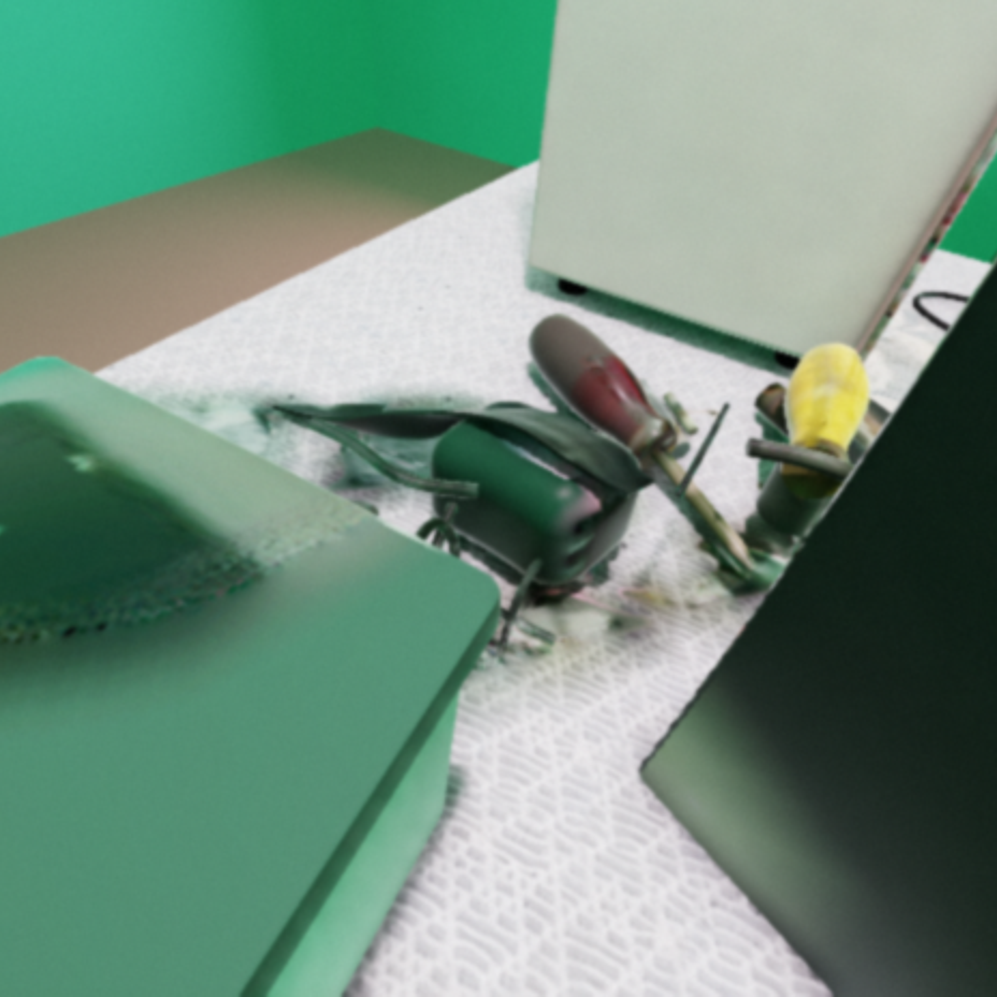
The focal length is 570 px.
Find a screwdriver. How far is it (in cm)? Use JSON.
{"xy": [632, 424], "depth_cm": 21.1}
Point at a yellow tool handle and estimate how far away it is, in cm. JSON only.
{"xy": [826, 383], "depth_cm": 19.7}
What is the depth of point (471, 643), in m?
0.07
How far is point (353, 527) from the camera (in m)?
0.08
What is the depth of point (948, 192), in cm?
21.2
